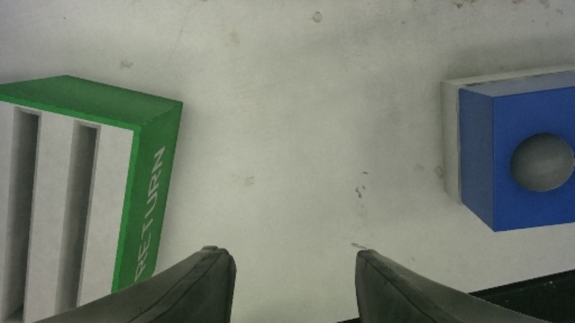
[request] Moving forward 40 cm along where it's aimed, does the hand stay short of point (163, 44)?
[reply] no
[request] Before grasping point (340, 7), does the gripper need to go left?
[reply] no
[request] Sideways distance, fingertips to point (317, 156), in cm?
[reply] right 2.1 cm
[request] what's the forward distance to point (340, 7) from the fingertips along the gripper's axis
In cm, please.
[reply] 21.1 cm
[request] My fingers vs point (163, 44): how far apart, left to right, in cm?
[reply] left 8.7 cm
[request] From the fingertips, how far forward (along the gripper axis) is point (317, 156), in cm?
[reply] 16.7 cm
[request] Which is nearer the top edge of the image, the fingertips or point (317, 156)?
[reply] point (317, 156)
